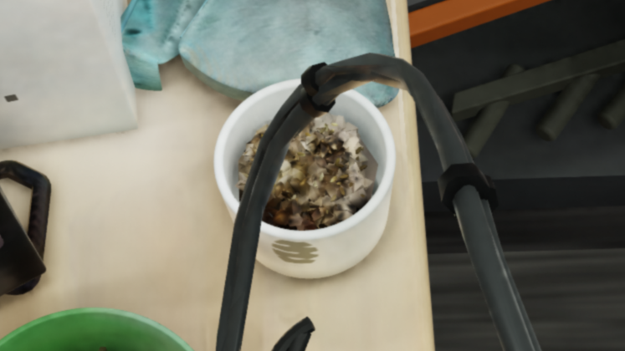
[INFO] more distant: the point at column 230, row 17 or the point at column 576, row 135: the point at column 576, row 135
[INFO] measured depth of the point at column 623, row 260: 173 cm
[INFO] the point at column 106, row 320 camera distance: 56 cm
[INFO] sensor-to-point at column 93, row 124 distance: 66 cm
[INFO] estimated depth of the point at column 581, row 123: 172 cm
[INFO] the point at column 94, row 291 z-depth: 63 cm
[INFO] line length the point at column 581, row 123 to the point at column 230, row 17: 114 cm
